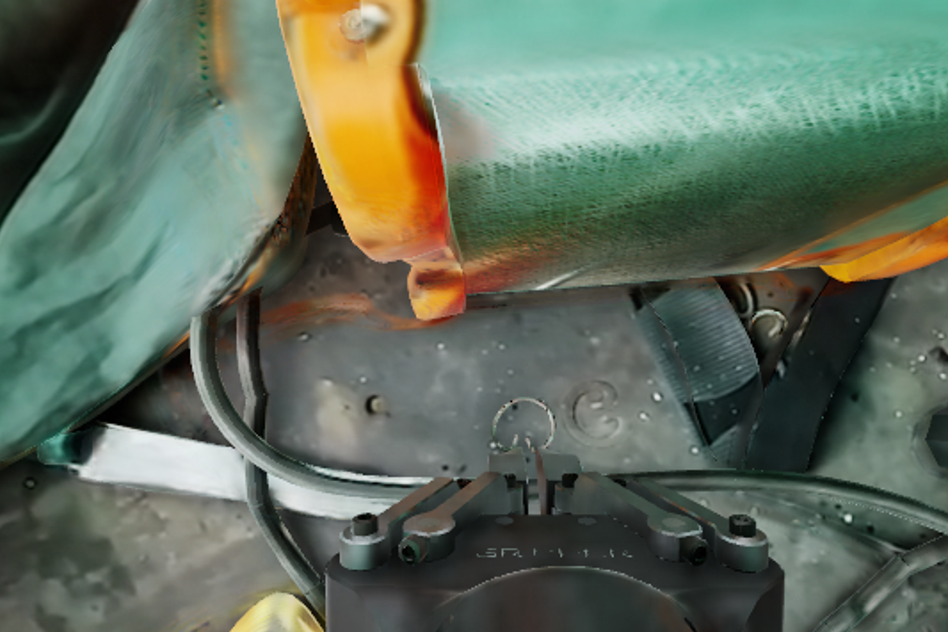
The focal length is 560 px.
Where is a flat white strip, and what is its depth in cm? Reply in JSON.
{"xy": [178, 463], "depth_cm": 28.5}
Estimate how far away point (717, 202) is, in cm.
18.5
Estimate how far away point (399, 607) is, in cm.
10.1
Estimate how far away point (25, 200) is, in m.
0.27
